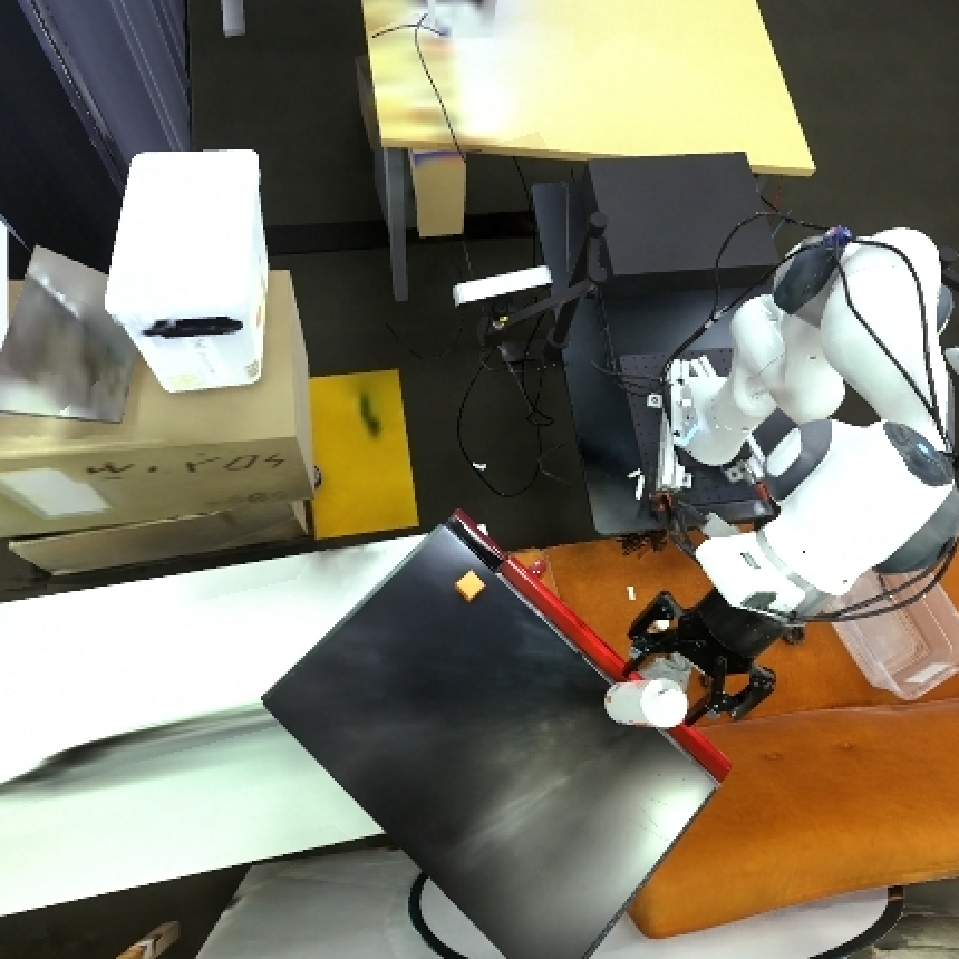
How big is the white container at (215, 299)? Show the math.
Real span ~ 48.1 cm
Edges: (186, 151), (186, 390)
Span in the image = 390 - 151 = 239 px
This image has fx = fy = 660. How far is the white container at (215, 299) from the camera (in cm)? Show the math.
Distance = focal length * real span / span in the image = 660 * 48.1 / 239 = 132.8 cm
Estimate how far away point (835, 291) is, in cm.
75.2
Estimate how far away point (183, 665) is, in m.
1.057
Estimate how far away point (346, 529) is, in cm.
223.8
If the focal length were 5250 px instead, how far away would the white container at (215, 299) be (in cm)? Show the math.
Distance = focal length * real span / span in the image = 5250 * 48.1 / 239 = 1056.6 cm
